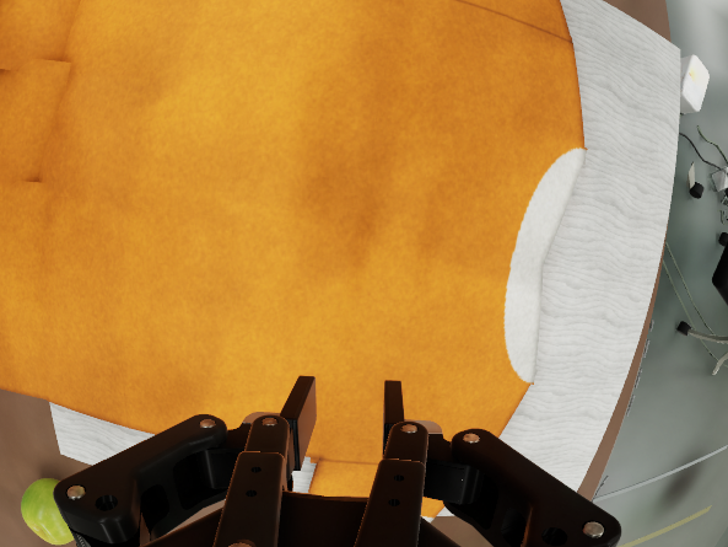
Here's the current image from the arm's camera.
From the look of it, pixel [220, 327] is 21.5 cm from the camera.
Measured from the camera, the board seen at [602, 232] is 23.2 cm away.
Relative to the camera, pixel [254, 318] sits at a depth of 21.6 cm.
The scene depth at pixel [569, 525] is 6.5 cm.
